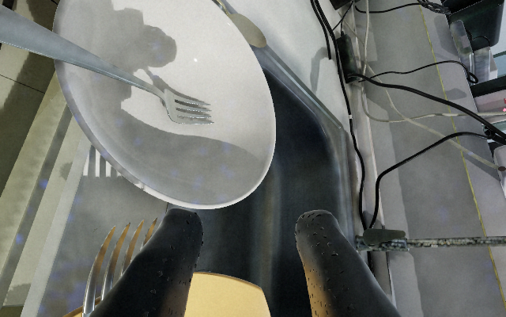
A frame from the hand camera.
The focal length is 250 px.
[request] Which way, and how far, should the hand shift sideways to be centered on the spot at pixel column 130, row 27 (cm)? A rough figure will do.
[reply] Left 9cm
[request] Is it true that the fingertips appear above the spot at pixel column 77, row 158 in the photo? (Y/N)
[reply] N
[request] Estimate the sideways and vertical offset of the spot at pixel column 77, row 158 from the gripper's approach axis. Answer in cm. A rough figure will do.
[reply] Left 13cm; down 3cm
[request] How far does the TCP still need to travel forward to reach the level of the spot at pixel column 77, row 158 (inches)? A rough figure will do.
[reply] 4in
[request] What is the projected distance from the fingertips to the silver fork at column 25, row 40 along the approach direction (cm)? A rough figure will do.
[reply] 4cm
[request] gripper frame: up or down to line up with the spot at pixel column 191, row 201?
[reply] Down
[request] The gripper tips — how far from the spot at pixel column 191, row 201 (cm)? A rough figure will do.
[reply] 7cm
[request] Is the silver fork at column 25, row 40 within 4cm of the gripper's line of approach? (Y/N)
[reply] N
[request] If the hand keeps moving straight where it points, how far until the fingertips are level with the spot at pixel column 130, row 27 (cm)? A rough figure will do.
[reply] 14cm
